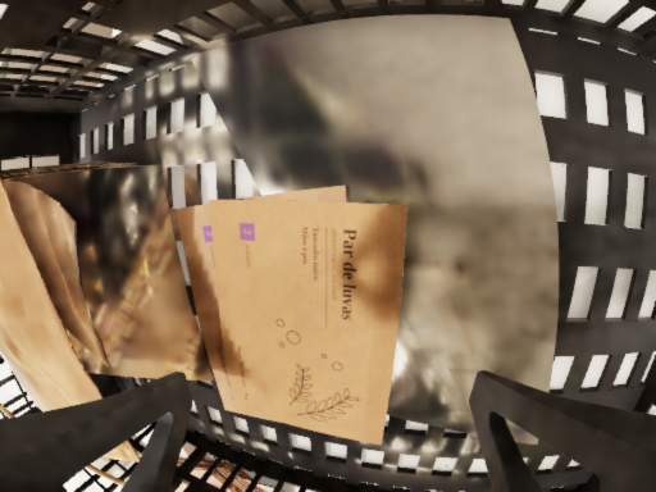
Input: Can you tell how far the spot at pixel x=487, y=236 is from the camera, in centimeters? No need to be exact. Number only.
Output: 15
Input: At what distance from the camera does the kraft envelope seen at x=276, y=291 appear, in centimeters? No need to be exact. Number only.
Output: 19
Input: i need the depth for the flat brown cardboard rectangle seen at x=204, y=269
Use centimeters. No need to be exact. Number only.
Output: 21
